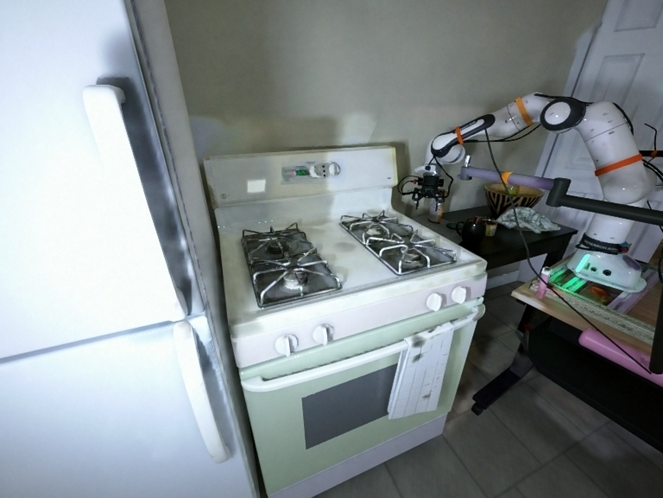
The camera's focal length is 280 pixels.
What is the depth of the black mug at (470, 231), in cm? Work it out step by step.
True span ≈ 13.7 cm
Opposite edges: (456, 231), (486, 231)
Span in pixels = 486 - 456 = 30 px
Distance from the camera = focal length × true span / span in pixels = 280 × 13.7 / 30 = 127.9 cm
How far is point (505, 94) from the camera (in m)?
1.568
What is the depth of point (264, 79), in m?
1.111
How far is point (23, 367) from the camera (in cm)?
40.4
